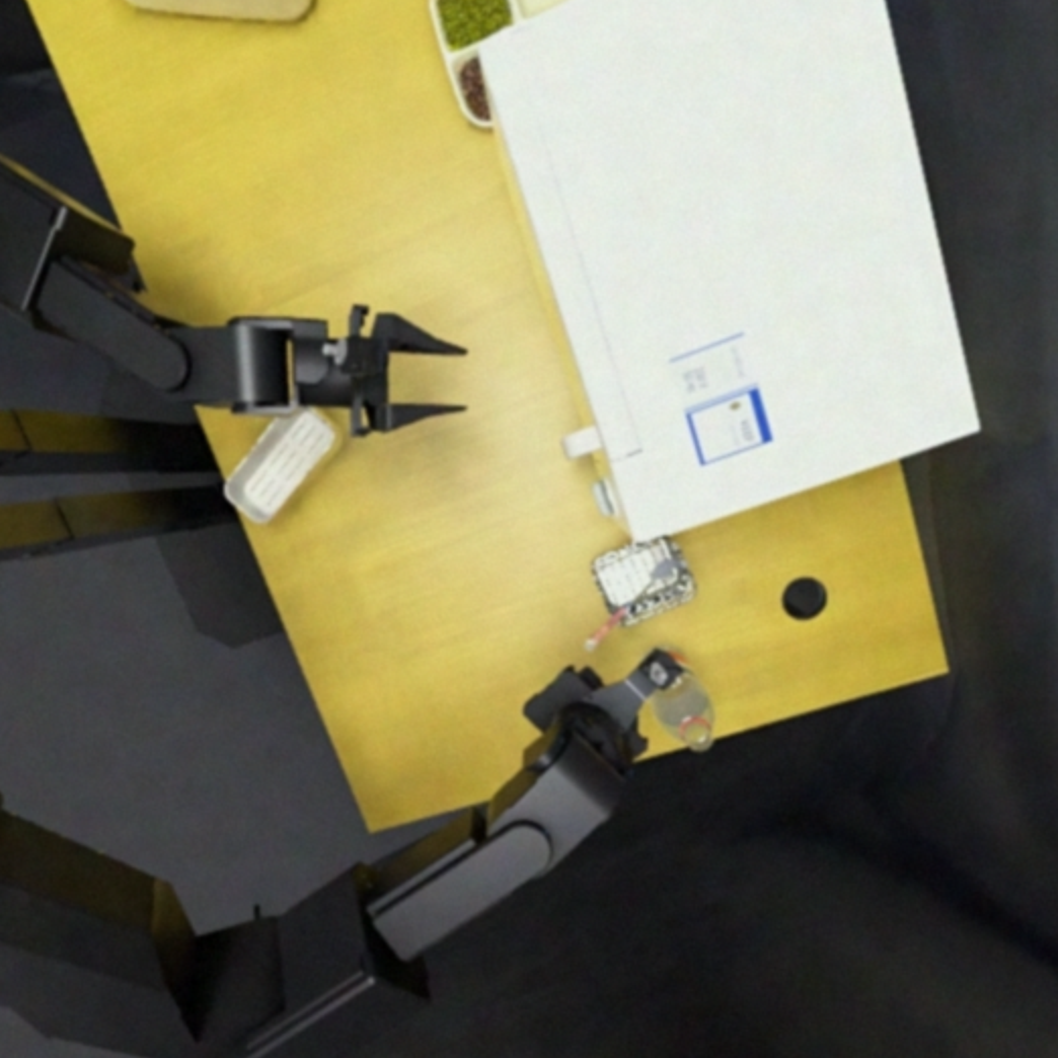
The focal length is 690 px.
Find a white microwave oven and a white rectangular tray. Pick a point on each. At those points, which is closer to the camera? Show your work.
White microwave oven: pixel (775, 78), depth ≈ 53.8 cm
White rectangular tray: pixel (294, 446), depth ≈ 87.1 cm
Comparison: 53.8 < 87.1
Answer: white microwave oven
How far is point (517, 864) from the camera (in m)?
0.516
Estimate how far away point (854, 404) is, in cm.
58.2
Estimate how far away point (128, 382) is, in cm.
137.8
